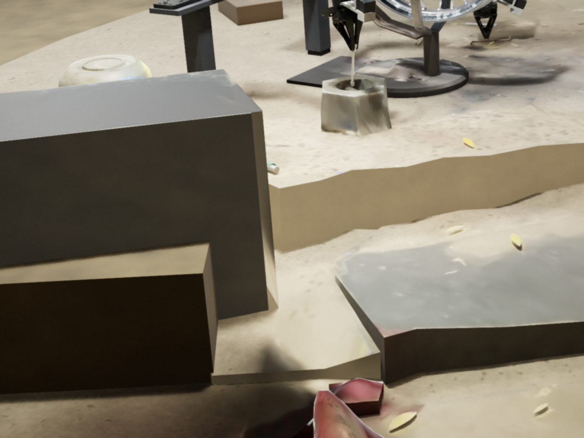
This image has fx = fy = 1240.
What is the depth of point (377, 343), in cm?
222.7
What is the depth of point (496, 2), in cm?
339.3
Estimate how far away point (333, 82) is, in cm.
287.1
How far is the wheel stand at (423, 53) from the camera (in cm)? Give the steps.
Actual size ~ 24.2 cm
Endpoints: (423, 1), (423, 97)
Apparent size = 97 - 1 = 96 px
Depth = focal length * actual size / apparent size = 1240 * 24.2 / 96 = 312.6 cm
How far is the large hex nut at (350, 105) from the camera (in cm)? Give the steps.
Actual size ~ 15.4 cm
Endpoints: (320, 110), (387, 101)
Apparent size = sqrt((387 - 320)**2 + (110 - 101)**2) = 68 px
Depth = focal length * actual size / apparent size = 1240 * 15.4 / 68 = 280.8 cm
